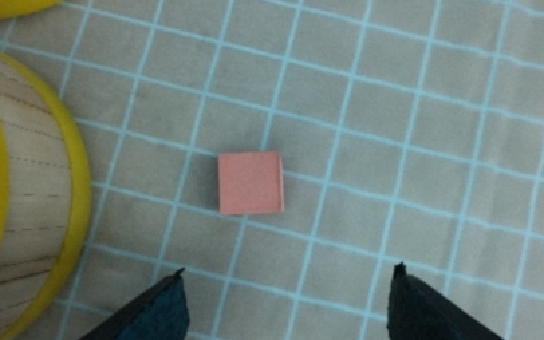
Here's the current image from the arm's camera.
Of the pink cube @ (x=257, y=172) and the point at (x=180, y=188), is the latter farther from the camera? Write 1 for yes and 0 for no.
1
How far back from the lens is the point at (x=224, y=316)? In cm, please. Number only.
16.2
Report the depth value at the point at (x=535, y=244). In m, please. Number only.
0.152
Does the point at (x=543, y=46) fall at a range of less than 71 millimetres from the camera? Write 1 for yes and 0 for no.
0
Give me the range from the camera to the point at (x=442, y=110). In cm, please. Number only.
17.3
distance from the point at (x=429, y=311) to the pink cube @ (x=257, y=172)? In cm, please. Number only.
10.2
